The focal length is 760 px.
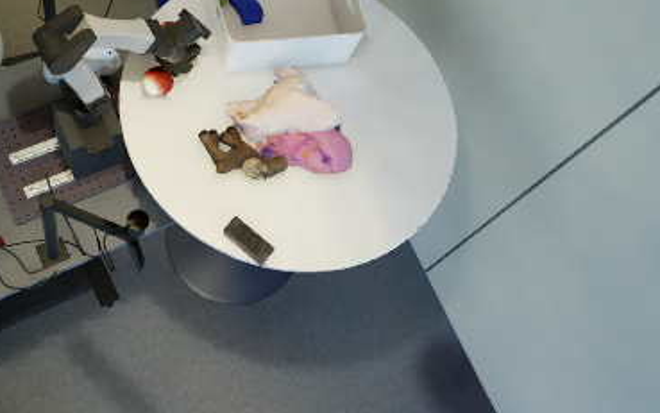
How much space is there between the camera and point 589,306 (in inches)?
92.67

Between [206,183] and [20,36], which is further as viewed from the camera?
[20,36]

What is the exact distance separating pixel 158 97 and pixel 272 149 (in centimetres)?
33.3

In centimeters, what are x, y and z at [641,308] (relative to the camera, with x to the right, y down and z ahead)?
(82.3, 26.6, 216.9)

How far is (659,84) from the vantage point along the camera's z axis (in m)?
1.86

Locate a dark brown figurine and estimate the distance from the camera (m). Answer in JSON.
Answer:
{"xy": [245, 161], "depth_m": 1.854}

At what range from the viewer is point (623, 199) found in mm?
2086

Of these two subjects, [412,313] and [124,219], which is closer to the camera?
[124,219]

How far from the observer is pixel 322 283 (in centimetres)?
304.5

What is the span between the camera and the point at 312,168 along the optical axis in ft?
6.42

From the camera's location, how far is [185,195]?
6.081 ft

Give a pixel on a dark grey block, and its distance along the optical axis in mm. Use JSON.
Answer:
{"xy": [256, 247], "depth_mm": 1825}

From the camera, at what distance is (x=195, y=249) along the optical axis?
9.612 ft

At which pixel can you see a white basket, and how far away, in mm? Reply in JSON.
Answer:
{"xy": [301, 15], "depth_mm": 2144}

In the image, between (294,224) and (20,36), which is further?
(20,36)

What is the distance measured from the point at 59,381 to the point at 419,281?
1441 mm

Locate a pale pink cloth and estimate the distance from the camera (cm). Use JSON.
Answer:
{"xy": [301, 109], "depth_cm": 190.4}

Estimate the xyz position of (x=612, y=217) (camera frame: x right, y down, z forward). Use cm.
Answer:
(74.9, 2.2, 214.3)

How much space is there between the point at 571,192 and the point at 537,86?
0.32 m

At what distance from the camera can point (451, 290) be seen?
3.04 metres

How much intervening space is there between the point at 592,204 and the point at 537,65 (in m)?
0.41
